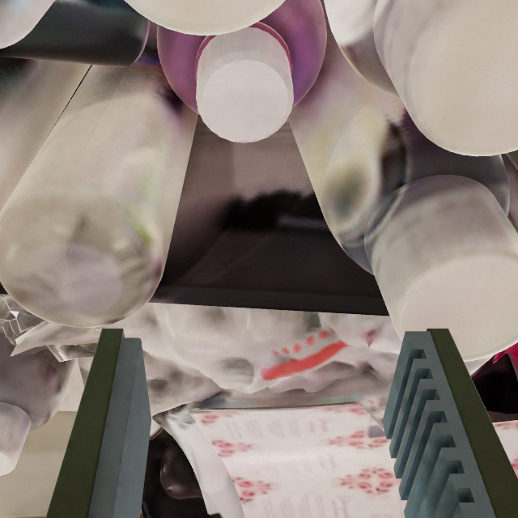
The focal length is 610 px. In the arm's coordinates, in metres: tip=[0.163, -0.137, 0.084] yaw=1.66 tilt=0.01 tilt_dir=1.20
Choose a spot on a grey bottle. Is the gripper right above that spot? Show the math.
Grey bottle: at (40, 383)
Spot straight below the gripper: (252, 119)
Offset right in the picture ≈ -0.111 m
Offset up in the picture ≈ -0.183 m
Picture right, in the arm's axes = (cos(yaw), sin(yaw)) = (cos(1.66), sin(1.66)) = (-0.089, 0.996)
Picture up, in the arm's axes = (-sin(yaw), cos(yaw)) = (-0.996, -0.089)
Move = offset right × picture right + offset up × picture up = -0.111 × (-0.089, 0.996) + (-0.183) × (-0.996, -0.089) = (0.192, -0.094) m
New position = tip + move = (0.163, -0.137) + (0.192, -0.094) = (0.355, -0.231) m
Length of the move = √(0.192² + (-0.094)²) = 0.214 m
Lined up (within 0.02 m)? 0.214 ≥ 0.02, so no
